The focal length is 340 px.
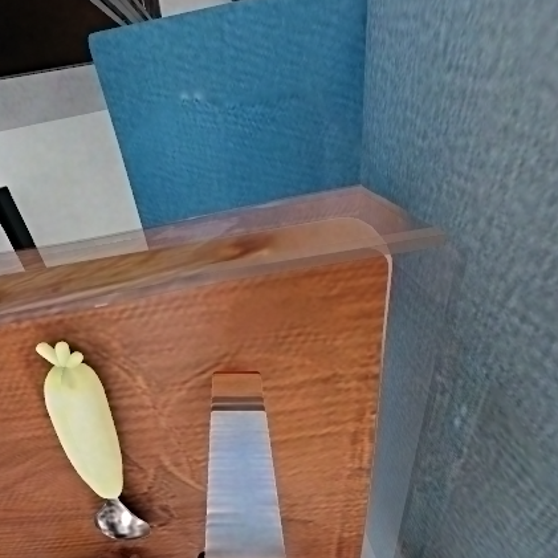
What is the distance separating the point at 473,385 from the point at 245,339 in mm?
155

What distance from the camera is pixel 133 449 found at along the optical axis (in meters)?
0.151

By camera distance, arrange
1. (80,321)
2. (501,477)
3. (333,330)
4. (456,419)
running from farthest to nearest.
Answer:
1. (456,419)
2. (501,477)
3. (333,330)
4. (80,321)

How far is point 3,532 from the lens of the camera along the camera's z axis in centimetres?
16.6

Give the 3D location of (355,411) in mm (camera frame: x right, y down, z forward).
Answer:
(33, 63, 160)

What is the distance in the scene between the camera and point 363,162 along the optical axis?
12.20 inches

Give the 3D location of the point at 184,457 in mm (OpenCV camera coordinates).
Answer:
(-50, 93, 158)

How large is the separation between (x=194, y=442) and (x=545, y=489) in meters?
0.173

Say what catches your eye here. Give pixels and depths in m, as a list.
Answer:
- utensil (69,396): 0.110 m

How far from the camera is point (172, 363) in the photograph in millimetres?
132

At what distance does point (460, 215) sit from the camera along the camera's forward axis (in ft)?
0.678

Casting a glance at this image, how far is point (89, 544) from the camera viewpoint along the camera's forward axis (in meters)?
0.183

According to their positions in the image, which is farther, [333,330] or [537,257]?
[537,257]

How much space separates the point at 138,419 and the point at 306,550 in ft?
0.533

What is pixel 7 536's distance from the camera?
0.552 feet

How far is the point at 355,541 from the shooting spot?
0.217m

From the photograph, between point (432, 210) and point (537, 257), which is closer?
point (537, 257)

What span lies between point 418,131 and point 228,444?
0.217 m
